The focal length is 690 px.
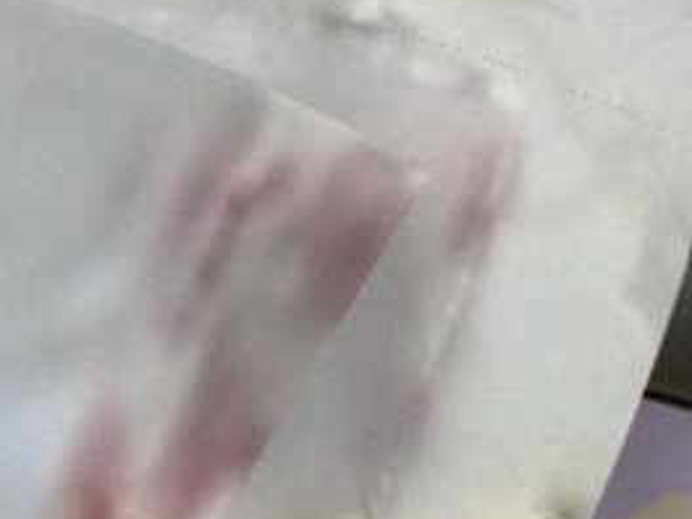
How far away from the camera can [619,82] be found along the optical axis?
112 millimetres

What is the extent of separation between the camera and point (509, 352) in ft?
0.354

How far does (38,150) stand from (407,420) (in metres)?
0.076

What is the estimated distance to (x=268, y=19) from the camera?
11.4cm

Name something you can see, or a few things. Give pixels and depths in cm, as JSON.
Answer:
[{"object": "flat packet", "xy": [61, 237], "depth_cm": 10.7}]

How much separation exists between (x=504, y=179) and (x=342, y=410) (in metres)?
0.046

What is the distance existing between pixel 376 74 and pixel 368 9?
0.012 metres

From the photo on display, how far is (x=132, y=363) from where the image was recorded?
104mm

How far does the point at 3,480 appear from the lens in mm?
100

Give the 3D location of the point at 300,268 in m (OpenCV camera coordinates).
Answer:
(-0.007, 0.001, 0.106)

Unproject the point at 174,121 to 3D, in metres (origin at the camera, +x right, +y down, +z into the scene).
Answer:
(-0.027, -0.023, 0.109)

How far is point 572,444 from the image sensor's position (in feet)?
0.350

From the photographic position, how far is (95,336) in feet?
0.343

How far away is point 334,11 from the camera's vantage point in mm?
113
